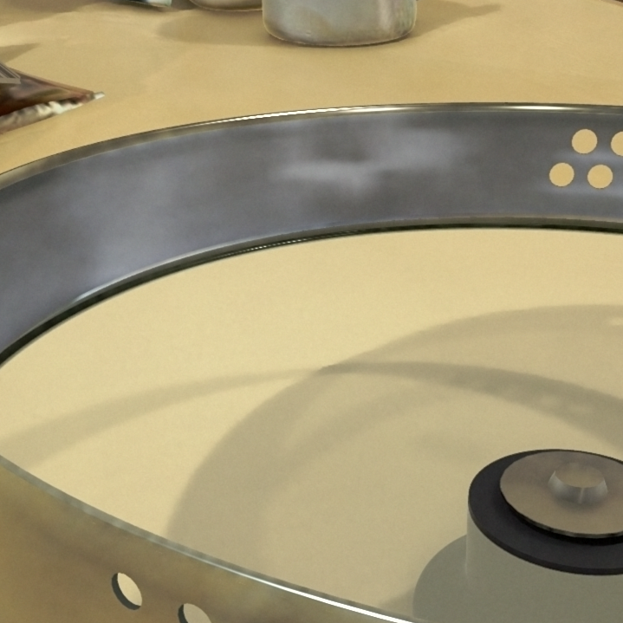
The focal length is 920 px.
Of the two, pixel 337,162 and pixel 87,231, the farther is pixel 337,162.
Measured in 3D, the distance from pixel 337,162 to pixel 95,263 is 68 mm.
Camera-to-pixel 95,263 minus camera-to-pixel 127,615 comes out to 122 mm.
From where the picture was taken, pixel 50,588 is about 70 mm away.
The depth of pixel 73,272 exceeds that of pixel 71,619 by 111 mm.
